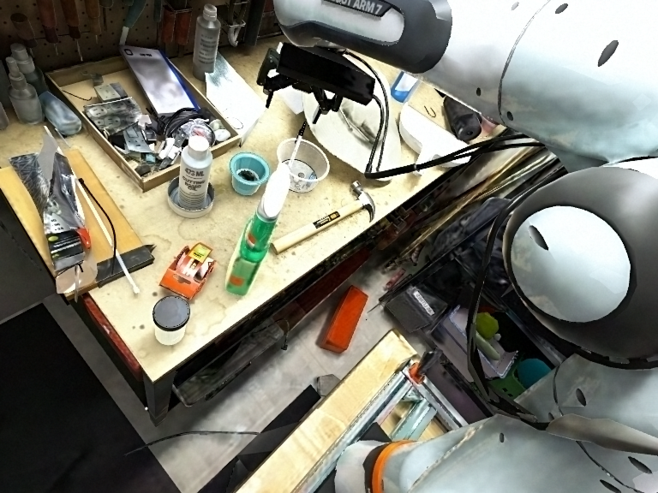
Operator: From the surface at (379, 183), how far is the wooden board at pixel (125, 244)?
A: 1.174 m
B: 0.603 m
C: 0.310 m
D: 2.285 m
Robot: B
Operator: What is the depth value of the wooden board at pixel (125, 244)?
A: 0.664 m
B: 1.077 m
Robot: A
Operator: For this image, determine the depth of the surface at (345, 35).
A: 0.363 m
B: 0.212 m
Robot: A
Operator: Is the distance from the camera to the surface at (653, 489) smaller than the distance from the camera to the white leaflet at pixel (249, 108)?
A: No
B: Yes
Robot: B
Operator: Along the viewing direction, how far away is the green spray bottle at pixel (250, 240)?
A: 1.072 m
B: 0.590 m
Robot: B
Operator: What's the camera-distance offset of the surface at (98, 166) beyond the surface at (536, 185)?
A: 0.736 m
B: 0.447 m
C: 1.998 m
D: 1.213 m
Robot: B
